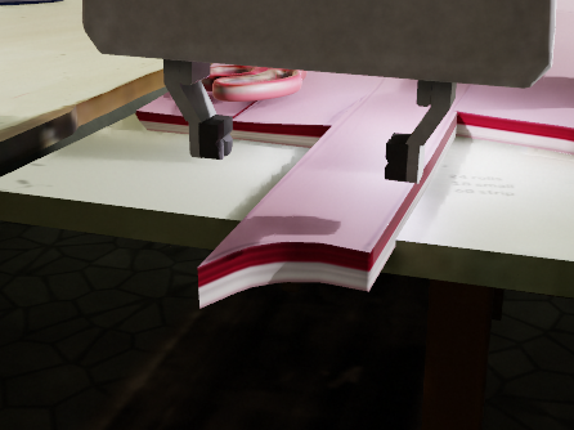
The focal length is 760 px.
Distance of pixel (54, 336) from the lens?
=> roughly 204 cm
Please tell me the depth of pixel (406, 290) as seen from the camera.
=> roughly 227 cm
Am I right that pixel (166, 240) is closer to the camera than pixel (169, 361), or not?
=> yep
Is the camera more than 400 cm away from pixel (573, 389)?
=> nope
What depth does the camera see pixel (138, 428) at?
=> roughly 168 cm
